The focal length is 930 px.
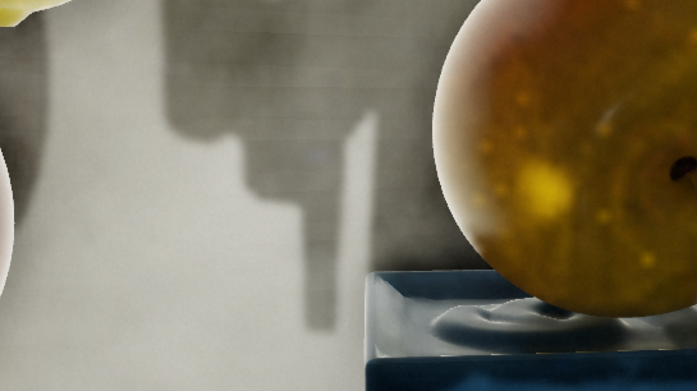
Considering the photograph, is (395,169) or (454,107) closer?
(454,107)

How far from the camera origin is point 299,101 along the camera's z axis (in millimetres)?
178

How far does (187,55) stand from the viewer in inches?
6.96

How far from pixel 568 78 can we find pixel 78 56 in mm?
99

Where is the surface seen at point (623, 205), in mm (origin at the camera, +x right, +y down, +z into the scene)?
(36, 1, 122)

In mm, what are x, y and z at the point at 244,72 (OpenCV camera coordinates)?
(-20, -23, 177)

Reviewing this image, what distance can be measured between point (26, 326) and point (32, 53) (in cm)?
5.4

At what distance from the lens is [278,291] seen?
0.602ft

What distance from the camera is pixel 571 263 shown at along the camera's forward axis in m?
0.13

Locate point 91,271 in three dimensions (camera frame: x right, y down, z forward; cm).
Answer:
(-5.1, 1.5, 18.4)

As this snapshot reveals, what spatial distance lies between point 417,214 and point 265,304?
0.114ft

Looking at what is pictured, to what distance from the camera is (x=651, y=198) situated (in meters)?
0.12

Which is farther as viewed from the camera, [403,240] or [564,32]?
[403,240]

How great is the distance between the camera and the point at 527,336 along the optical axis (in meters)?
0.14

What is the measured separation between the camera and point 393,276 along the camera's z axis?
7.04 inches

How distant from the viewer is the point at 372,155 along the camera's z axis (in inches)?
7.04

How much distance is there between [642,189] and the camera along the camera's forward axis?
12.3 cm

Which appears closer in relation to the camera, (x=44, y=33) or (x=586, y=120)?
(x=586, y=120)

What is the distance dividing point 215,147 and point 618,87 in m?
0.09
